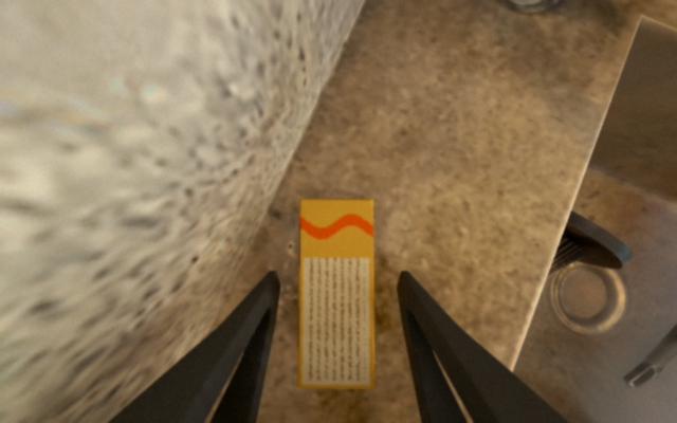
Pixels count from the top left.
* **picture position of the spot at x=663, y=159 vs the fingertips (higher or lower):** higher
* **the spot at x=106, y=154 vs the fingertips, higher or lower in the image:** higher
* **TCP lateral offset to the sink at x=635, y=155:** right: 335 mm
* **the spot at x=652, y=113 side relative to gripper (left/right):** right
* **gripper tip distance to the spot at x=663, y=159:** 380 mm
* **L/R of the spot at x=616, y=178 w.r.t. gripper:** right
